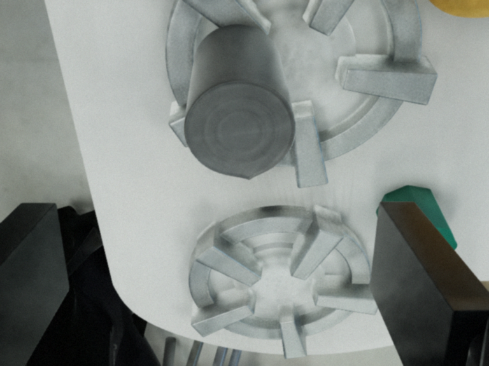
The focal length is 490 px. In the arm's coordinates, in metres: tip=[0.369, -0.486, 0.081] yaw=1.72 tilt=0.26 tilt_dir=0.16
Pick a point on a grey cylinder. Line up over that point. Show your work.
Grey cylinder: at (252, 125)
Spot straight below the gripper: (232, 14)
Offset right in the picture ~ 0.009 m
Offset up in the picture ~ -0.024 m
Picture right, in the arm's axes = (cos(yaw), sin(yaw)) = (cos(1.72), sin(1.72)) = (-0.149, 0.989)
Picture up, in the arm's axes = (-sin(yaw), cos(yaw)) = (-0.989, -0.149)
Move = offset right * picture right + offset up * picture up = 0.009 * (-0.149, 0.989) + (-0.024) * (-0.989, -0.149) = (0.022, 0.012) m
New position = tip + move = (0.369, -0.486) + (0.022, 0.012) = (0.391, -0.474) m
Length of the move = sqrt(0.022**2 + 0.012**2) = 0.025 m
Lined up already (within 0.02 m)? 0.025 >= 0.02, so no
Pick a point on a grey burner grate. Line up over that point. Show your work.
Grey burner grate: at (250, 287)
Spot straight below the gripper: (232, 14)
Offset right in the picture ~ 0.009 m
Offset up in the picture ~ -0.207 m
Picture right, in the arm's axes = (cos(yaw), sin(yaw)) = (cos(1.72), sin(1.72)) = (-0.149, 0.989)
Picture up, in the arm's axes = (-sin(yaw), cos(yaw)) = (-0.989, -0.149)
Move = offset right * picture right + offset up * picture up = 0.009 * (-0.149, 0.989) + (-0.207) * (-0.989, -0.149) = (0.203, 0.040) m
New position = tip + move = (0.369, -0.486) + (0.203, 0.040) = (0.572, -0.446) m
Length of the move = sqrt(0.203**2 + 0.040**2) = 0.207 m
Lined up already (within 0.02 m)? 0.207 >= 0.02, so no
